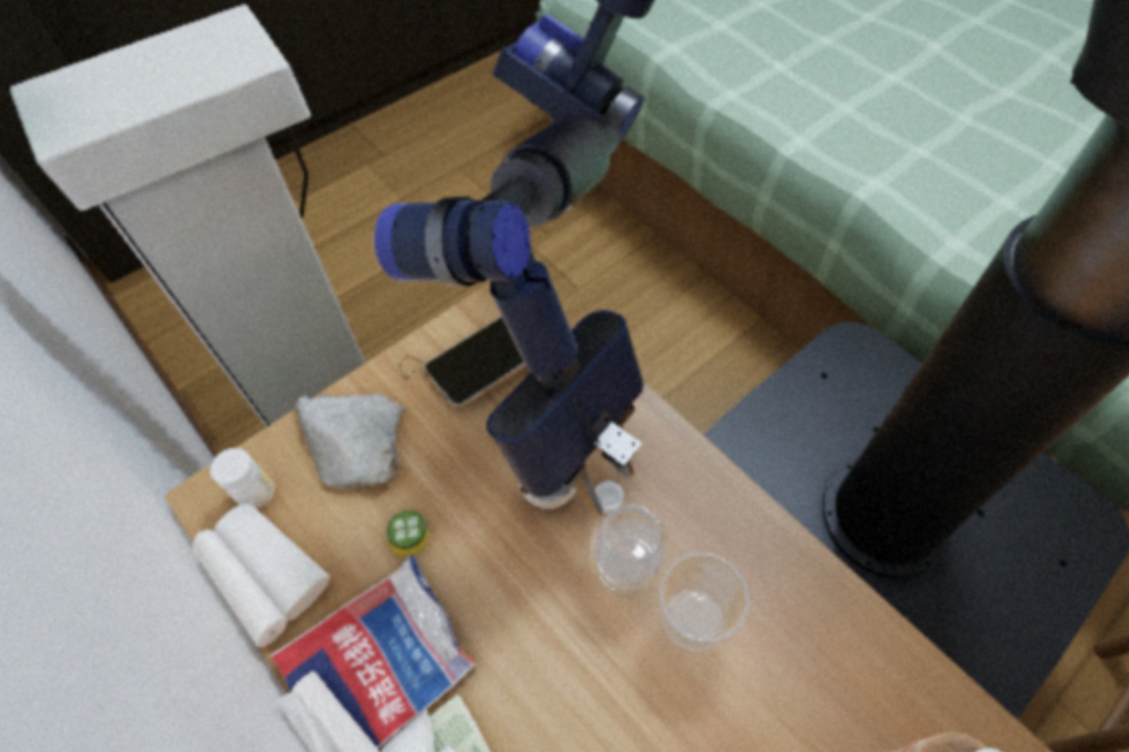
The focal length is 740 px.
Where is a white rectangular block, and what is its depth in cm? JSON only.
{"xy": [189, 120], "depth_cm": 69.9}
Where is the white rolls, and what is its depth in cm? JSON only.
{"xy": [280, 568], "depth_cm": 70.7}
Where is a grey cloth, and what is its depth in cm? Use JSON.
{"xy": [345, 432], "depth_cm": 78.9}
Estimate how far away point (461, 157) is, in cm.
216.7
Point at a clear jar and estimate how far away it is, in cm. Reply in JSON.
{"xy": [637, 562], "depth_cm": 66.4}
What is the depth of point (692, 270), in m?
1.94
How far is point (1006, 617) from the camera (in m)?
1.06
